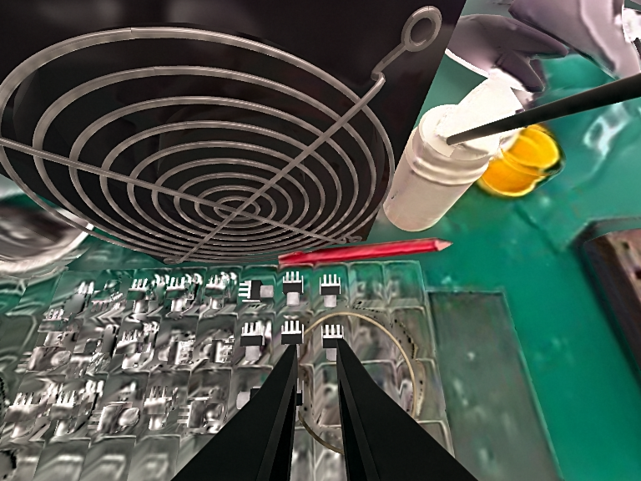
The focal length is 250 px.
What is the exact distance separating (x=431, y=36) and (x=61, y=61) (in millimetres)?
90

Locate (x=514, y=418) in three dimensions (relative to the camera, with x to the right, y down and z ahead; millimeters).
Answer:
(89, 82, 116)

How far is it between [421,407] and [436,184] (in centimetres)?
10.1

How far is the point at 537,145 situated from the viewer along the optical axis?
166 millimetres

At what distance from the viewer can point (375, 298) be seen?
136mm

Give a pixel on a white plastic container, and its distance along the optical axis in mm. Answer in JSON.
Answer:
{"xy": [446, 169], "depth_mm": 105}

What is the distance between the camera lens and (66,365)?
0.12 meters

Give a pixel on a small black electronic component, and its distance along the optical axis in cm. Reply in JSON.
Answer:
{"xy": [292, 291], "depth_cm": 12.7}

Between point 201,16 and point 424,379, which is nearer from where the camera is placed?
point 201,16

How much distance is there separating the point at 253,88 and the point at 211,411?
0.13 meters

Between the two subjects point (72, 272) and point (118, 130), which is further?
point (72, 272)

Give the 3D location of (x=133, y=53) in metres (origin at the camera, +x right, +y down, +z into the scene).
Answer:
(-0.048, -0.048, 0.065)

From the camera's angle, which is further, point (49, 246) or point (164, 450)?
point (49, 246)

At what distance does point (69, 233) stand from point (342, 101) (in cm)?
16.4

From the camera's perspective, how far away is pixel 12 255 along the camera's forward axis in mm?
130

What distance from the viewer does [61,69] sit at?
0.07 m

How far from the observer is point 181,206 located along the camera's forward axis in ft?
0.33

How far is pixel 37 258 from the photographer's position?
0.454 ft

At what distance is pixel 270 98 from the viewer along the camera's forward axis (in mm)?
80
